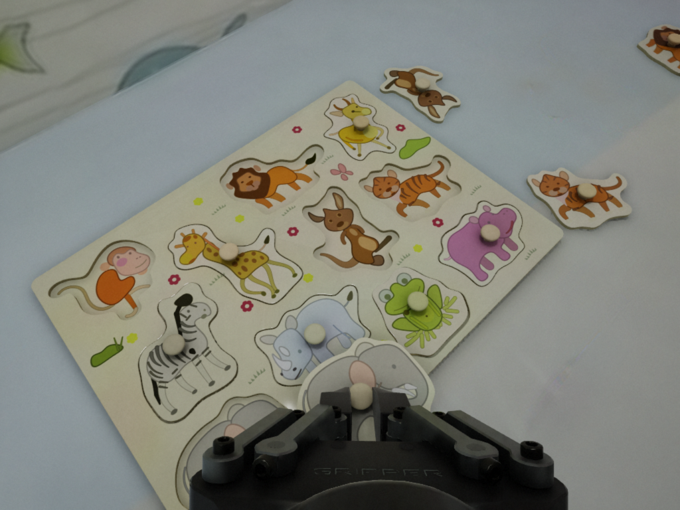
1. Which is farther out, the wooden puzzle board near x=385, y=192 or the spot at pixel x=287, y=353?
the wooden puzzle board near x=385, y=192
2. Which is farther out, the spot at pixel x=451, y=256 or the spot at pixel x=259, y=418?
the spot at pixel x=451, y=256
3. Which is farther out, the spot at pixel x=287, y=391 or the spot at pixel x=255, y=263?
the spot at pixel x=255, y=263
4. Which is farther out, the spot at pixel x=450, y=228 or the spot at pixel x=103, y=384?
the spot at pixel x=450, y=228
